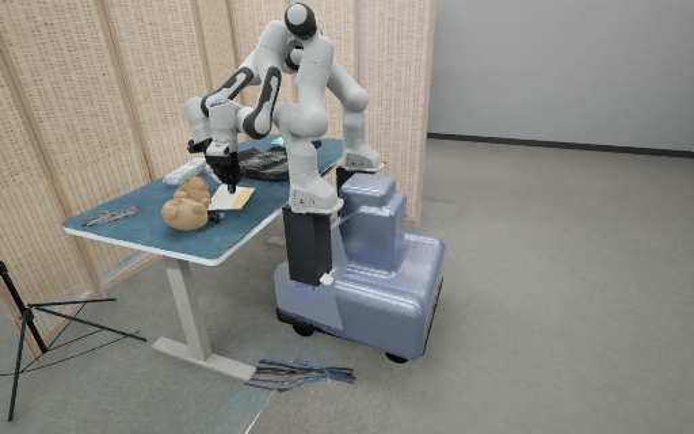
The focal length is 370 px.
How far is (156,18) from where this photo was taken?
201.2cm

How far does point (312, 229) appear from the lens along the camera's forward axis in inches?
57.53

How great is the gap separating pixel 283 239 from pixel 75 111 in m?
1.404

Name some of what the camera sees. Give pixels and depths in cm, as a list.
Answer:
- brown capybara plush (187, 213): 126.7 cm
- light stand (29, 319): 161.5 cm

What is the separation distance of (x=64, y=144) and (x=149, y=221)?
873 millimetres

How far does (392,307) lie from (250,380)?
2.359ft

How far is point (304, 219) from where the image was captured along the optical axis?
1455mm

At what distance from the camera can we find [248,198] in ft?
5.111

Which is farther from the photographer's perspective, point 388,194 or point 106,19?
point 106,19

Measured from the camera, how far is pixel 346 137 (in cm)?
180.8

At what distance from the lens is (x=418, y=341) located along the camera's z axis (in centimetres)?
149.1

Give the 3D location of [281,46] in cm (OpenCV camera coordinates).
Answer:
(-23.3, -60.3, 131.6)

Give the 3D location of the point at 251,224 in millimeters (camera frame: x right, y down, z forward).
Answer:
(-348, 27, 1350)

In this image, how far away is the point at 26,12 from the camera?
1600 mm

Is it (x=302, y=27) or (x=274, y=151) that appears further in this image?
(x=274, y=151)

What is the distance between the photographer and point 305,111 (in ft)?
4.160

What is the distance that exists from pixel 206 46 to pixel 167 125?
0.535 meters

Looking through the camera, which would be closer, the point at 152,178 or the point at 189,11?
the point at 189,11
